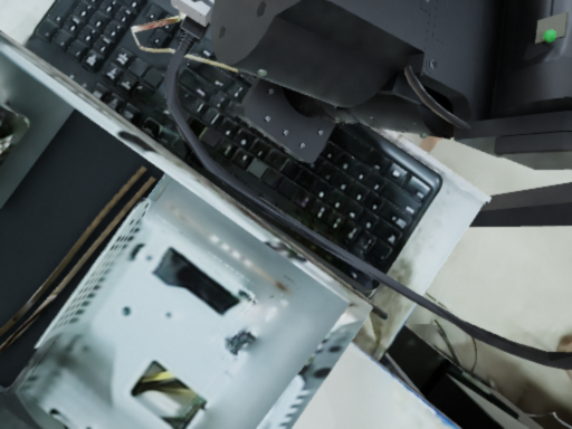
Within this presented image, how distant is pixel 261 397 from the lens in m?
0.254

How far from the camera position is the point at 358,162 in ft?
1.508

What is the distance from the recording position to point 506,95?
0.493 feet

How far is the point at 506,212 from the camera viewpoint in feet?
2.373

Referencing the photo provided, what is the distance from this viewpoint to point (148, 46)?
0.463 m

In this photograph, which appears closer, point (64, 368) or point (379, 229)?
point (64, 368)

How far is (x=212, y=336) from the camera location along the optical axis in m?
0.255

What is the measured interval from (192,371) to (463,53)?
8.36 inches

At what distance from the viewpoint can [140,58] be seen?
462 mm

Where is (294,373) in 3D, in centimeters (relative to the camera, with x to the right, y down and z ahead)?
(0.5, 9.2, 25.5)

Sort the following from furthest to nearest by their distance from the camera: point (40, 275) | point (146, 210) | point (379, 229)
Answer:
point (379, 229) → point (40, 275) → point (146, 210)

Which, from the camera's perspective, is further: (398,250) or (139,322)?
(398,250)

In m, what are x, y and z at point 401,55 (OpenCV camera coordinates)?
(0.041, -0.057, 0.157)

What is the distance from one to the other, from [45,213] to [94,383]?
0.175 metres

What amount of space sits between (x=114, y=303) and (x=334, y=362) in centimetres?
12.9

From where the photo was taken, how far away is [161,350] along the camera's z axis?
9.99 inches

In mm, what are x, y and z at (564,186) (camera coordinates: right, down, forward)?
(381, -39, 601)

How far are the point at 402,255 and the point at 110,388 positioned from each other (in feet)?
1.034

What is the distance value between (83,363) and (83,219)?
0.150 metres

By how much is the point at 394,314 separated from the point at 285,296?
0.803ft

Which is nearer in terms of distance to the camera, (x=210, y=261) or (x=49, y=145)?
(x=210, y=261)

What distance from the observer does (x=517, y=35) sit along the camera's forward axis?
149 mm

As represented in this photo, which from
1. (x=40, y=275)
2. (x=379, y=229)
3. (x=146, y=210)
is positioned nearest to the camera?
(x=146, y=210)
